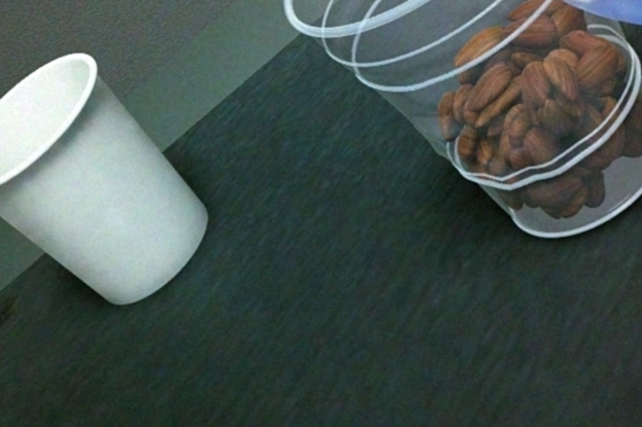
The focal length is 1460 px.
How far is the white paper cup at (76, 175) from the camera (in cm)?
69.2
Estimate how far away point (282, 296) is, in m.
0.595
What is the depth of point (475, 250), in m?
0.538
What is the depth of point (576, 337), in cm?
47.4
